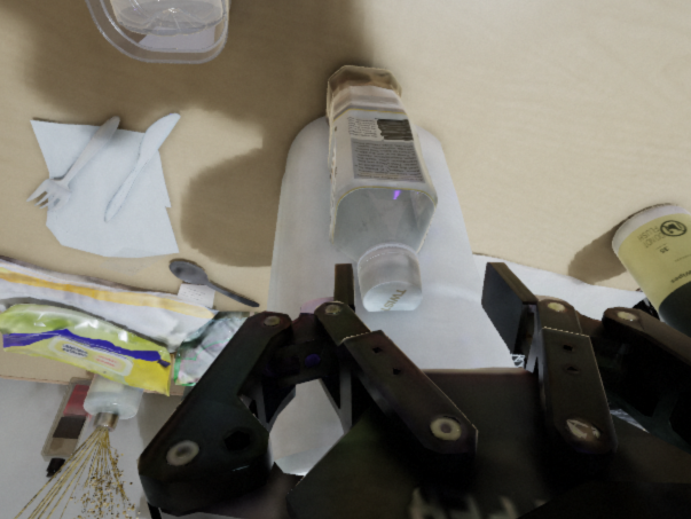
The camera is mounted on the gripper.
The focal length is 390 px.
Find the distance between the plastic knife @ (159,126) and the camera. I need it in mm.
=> 345
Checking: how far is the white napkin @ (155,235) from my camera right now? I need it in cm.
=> 44
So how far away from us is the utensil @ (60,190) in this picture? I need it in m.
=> 0.39
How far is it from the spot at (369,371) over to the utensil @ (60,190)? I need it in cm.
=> 43
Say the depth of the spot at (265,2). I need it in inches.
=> 11
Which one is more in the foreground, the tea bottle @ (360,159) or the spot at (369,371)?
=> spot at (369,371)
